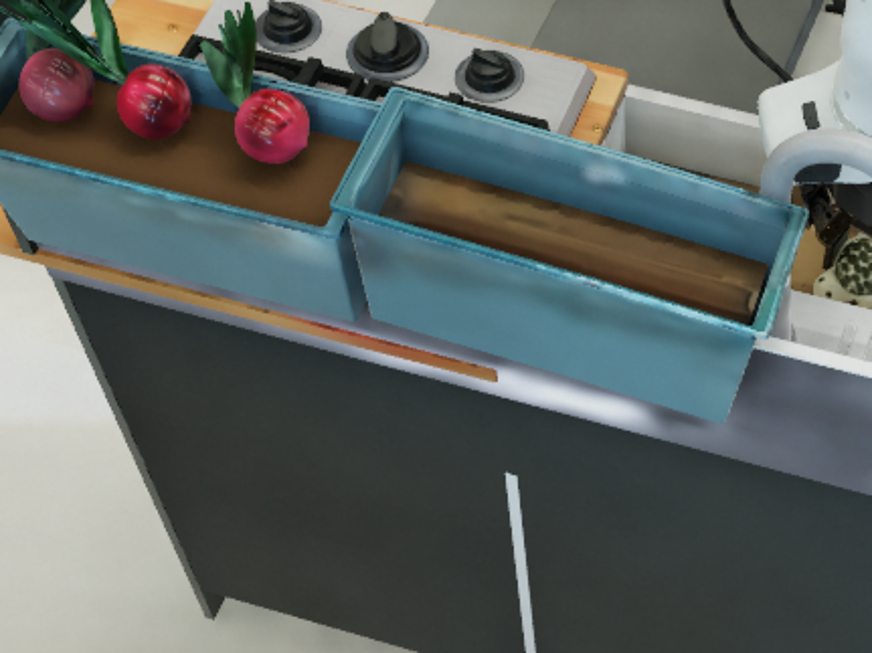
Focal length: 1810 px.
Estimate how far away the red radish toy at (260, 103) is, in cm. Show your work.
Physical size ≈ 8.9 cm
Edge pixels: (219, 24), (289, 159)
Size in pixels = √((289 - 219)² + (159 - 24)²) = 152 px
Depth = focal length · physical size / size in pixels = 1810 · 8.9 / 152 = 106.0 cm
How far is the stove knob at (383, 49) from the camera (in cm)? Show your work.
Physical size ≈ 4.6 cm
Edge pixels: (365, 68), (407, 26)
Size in pixels = √((407 - 365)² + (68 - 26)²) = 59 px
Depth = focal length · physical size / size in pixels = 1810 · 4.6 / 59 = 141.1 cm
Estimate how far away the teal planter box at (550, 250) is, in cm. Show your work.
Physical size ≈ 26.3 cm
Edge pixels: (338, 187), (774, 318)
Size in pixels = √((774 - 338)² + (318 - 187)²) = 455 px
Depth = focal length · physical size / size in pixels = 1810 · 26.3 / 455 = 104.6 cm
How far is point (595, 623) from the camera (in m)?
1.51
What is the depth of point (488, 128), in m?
1.09
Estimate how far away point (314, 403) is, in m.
1.35
